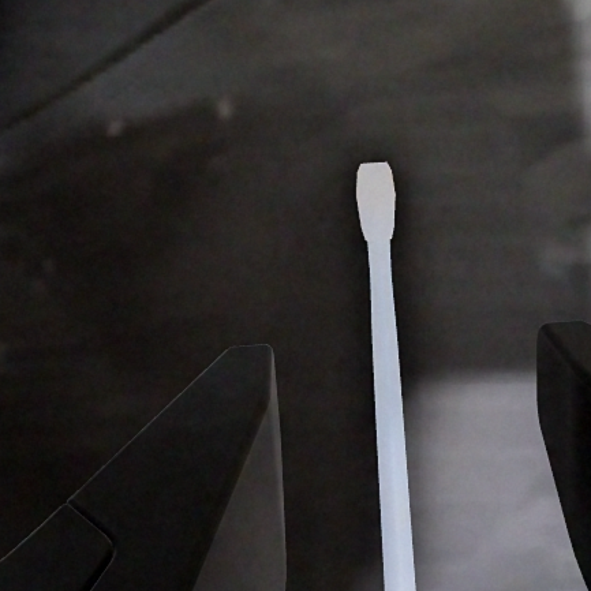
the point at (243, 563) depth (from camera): 3.2 inches
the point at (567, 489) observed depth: 4.0 inches
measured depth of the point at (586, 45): 7.2 inches
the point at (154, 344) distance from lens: 7.6 inches
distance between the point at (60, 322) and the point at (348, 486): 2.1 inches
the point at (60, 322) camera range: 7.5 inches
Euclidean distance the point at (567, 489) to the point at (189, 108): 4.1 inches
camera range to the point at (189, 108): 7.3 inches
